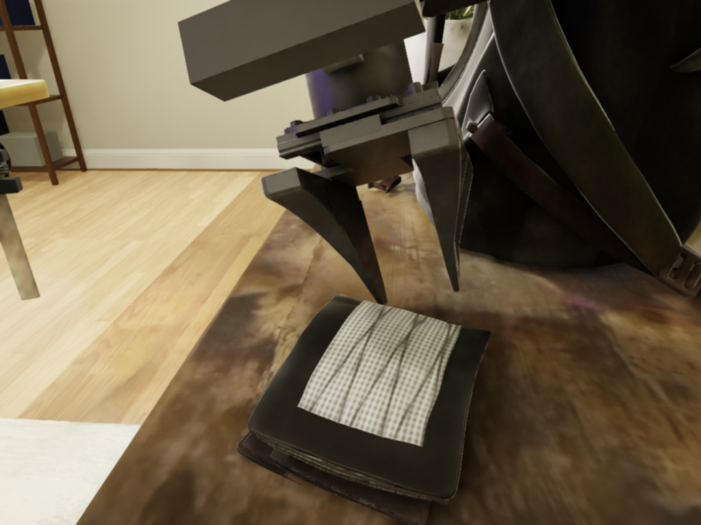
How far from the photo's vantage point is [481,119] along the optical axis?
32.0cm

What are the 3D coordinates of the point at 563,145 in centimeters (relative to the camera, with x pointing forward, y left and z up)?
(30.3, -13.0, 7.1)

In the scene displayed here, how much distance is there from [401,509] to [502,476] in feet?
0.151

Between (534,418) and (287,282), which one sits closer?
(534,418)

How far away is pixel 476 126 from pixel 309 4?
0.564 ft

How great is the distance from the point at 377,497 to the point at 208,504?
0.068 m

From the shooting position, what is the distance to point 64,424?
4.247 ft

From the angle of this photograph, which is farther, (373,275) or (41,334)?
(41,334)

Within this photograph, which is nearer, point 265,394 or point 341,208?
point 265,394

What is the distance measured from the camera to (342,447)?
0.200m

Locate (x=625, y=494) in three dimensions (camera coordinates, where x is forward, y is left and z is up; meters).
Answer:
(0.198, -0.110, -0.093)

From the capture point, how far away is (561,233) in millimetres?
352

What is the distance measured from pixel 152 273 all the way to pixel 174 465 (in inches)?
79.63

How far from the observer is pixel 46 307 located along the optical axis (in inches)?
73.31

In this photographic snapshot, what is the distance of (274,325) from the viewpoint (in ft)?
1.040

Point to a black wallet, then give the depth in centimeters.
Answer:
(384, 412), 20.9 centimeters

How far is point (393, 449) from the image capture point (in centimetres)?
19.8

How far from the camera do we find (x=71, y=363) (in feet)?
5.078
